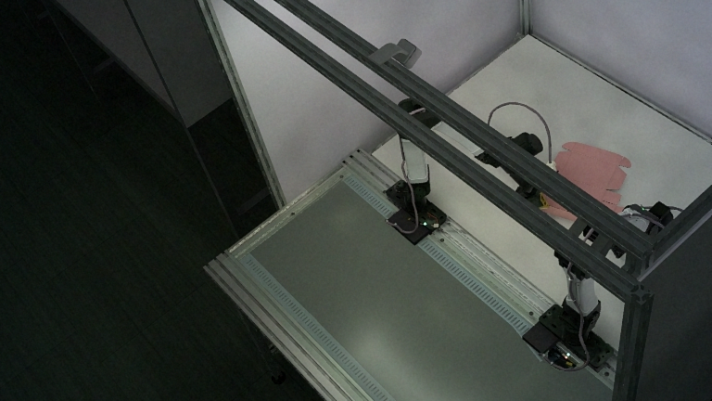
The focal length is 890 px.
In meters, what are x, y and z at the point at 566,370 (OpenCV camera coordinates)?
(0.527, 0.425, 2.236)

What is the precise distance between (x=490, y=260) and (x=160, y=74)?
122.4 centimetres

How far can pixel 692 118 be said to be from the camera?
2683mm

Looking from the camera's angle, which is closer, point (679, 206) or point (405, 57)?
point (405, 57)

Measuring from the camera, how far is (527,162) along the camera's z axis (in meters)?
1.445

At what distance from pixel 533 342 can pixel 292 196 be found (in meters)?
0.875

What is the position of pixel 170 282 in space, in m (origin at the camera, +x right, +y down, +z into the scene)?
(-0.751, 0.332, 3.616)

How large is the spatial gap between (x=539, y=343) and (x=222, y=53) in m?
1.095

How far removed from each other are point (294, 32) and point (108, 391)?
80.22 inches

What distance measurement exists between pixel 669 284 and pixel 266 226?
1489 millimetres

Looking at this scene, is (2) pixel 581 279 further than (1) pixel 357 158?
No

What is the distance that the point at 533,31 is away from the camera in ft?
10.017

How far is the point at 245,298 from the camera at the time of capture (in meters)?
2.567

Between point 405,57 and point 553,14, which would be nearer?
point 405,57

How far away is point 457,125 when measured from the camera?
5.037 feet

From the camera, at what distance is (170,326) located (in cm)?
348.8

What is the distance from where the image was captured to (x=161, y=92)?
10.339 ft

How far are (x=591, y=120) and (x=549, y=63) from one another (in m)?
0.280

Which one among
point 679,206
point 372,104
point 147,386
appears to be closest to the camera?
point 372,104

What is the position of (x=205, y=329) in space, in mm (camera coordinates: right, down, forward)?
(-581, 496, 3453)

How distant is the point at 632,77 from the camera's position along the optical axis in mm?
2785

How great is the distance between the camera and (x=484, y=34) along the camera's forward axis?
9.655 ft

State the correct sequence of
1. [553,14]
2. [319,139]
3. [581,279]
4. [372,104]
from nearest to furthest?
[372,104]
[581,279]
[319,139]
[553,14]
